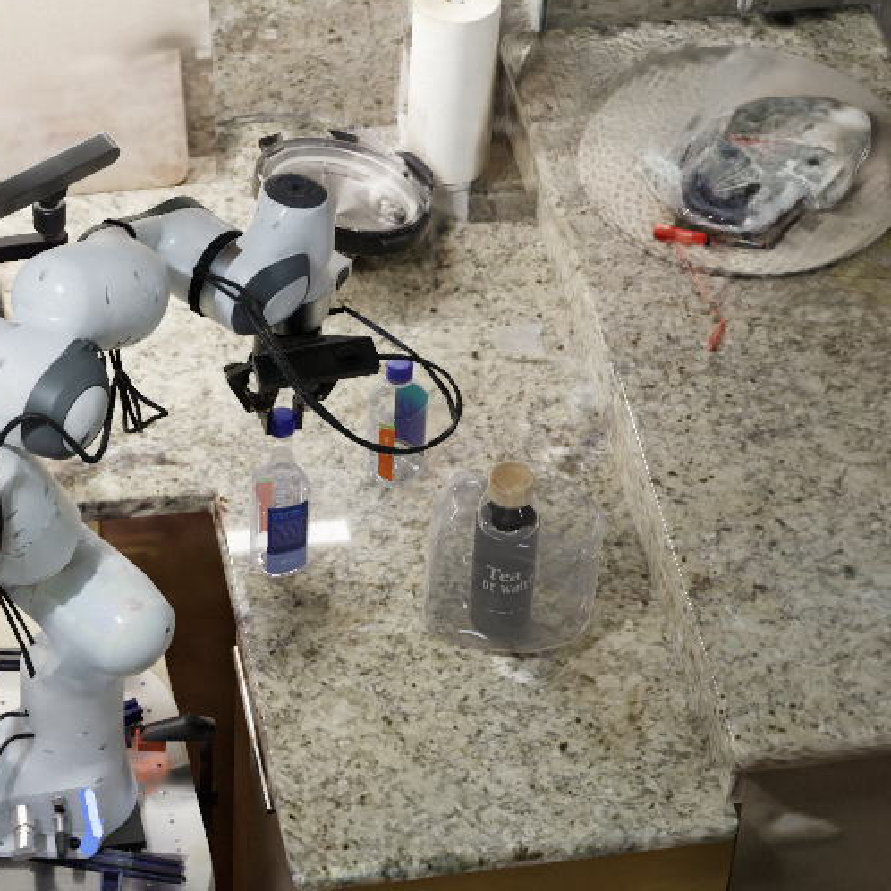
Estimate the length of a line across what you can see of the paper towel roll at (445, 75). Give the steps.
True size ~ 10.7 cm
Endpoints: (409, 73), (495, 78)
Apparent size = sqrt((495 - 409)**2 + (78 - 73)**2) = 86 px
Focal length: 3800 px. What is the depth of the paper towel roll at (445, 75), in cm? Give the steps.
Depth = focal length * true size / apparent size = 3800 * 10.7 / 86 = 472.8 cm
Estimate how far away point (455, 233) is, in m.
4.798
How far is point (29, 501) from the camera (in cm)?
370.3
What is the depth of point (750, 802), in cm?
414.9
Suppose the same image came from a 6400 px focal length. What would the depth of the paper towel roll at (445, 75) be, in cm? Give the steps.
Depth = focal length * true size / apparent size = 6400 * 10.7 / 86 = 796.3 cm
